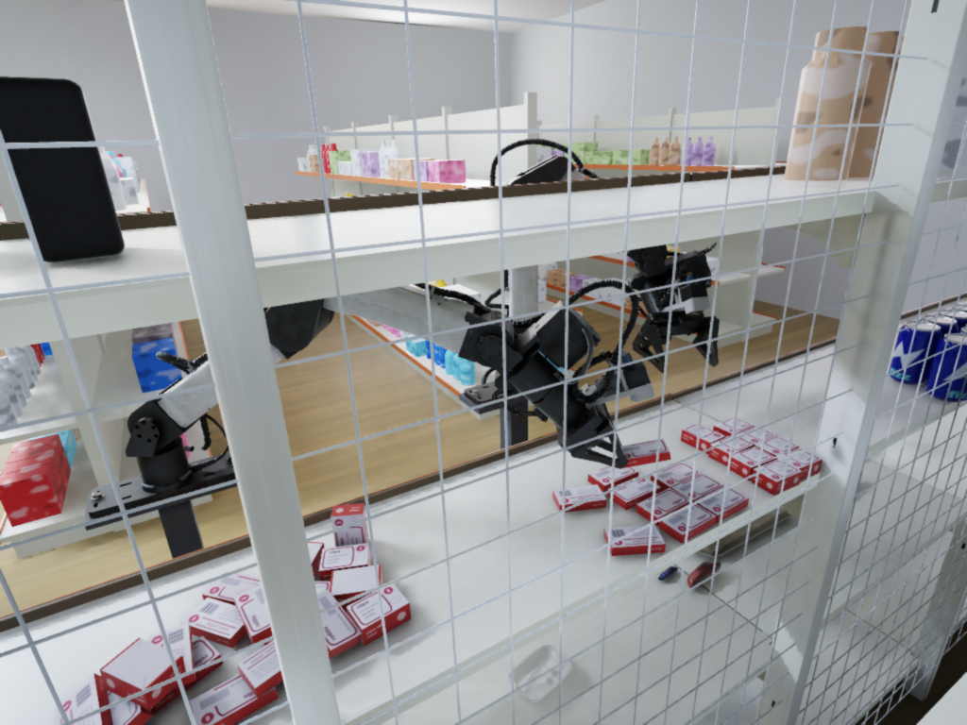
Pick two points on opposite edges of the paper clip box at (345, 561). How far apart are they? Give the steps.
True span ≈ 5.7 cm
Edge pixels: (320, 565), (371, 558)
Apparent span = sqrt((371 - 320)^2 + (565 - 558)^2) = 51 px
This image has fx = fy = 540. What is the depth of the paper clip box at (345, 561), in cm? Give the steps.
Depth = focal length * true span / apparent span = 540 * 5.7 / 51 = 60.4 cm
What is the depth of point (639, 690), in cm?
88.1
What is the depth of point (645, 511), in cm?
71.6
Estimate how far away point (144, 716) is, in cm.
46.4
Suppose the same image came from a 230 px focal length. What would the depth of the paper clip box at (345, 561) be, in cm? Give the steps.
Depth = focal length * true span / apparent span = 230 * 5.7 / 51 = 25.7 cm
